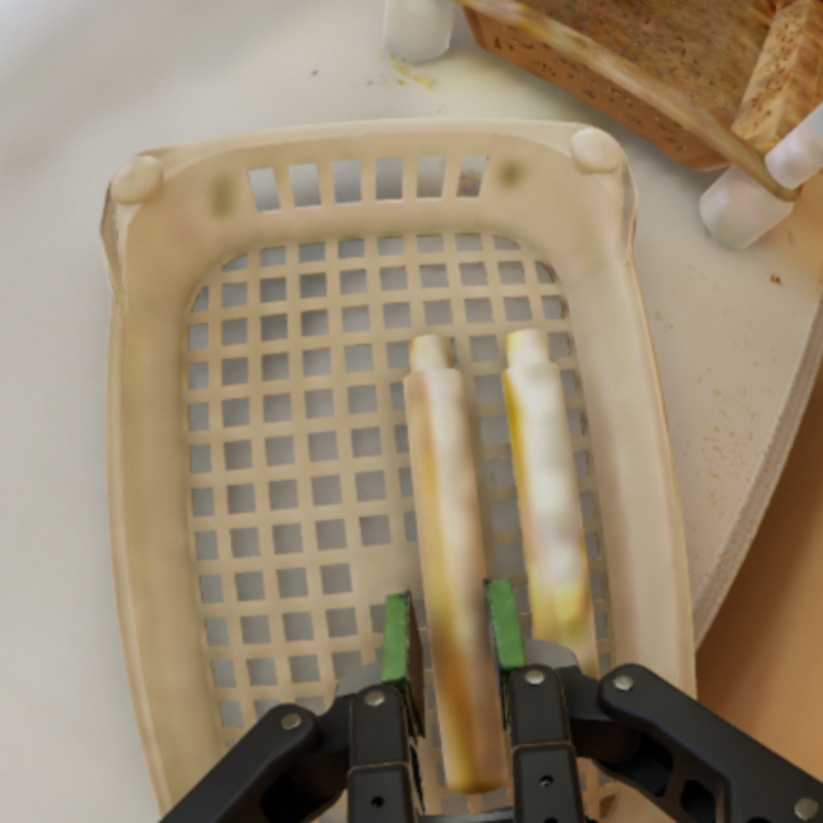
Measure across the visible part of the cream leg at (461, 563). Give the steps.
True size ≈ 1.9 cm
Opposite edges: (421, 567), (484, 561)
Size in the image = √((484 − 421)² + (567 − 561)²) = 63 px
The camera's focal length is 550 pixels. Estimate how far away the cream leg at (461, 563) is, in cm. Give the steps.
Depth = focal length × true size / size in the image = 550 × 1.9 / 63 = 16.6 cm
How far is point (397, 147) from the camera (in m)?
0.160
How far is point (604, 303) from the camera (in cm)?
18.1
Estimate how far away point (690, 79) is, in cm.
22.6
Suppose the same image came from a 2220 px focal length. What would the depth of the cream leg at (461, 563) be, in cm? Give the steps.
Depth = focal length × true size / size in the image = 2220 × 1.9 / 63 = 67.0 cm
